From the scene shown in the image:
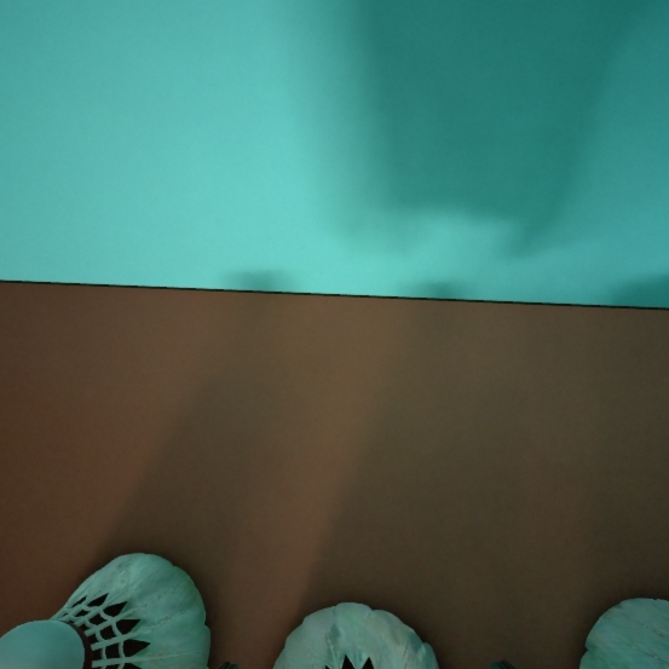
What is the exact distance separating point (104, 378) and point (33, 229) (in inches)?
3.13

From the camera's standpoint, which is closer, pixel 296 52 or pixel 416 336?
pixel 296 52

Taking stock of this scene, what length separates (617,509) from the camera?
194mm

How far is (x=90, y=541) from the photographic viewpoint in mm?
196

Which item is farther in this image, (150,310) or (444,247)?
(150,310)

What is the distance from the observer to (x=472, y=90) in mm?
158

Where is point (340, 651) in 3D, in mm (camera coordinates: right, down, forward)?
(2, 101, 150)

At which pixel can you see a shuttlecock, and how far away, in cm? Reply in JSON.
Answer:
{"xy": [301, 659], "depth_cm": 15.6}

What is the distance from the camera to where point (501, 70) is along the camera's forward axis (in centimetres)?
15.2

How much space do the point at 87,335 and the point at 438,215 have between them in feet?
0.613

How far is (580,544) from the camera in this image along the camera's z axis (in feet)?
0.614

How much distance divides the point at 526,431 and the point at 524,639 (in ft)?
0.270

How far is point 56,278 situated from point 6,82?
0.119 metres

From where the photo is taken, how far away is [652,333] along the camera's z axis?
0.785 feet

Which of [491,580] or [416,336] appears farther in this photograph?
[416,336]

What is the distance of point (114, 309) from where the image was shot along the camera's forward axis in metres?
0.259

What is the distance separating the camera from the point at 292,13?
14.4cm

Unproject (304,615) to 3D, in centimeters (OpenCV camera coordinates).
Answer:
(-1.1, 10.6, 17.9)
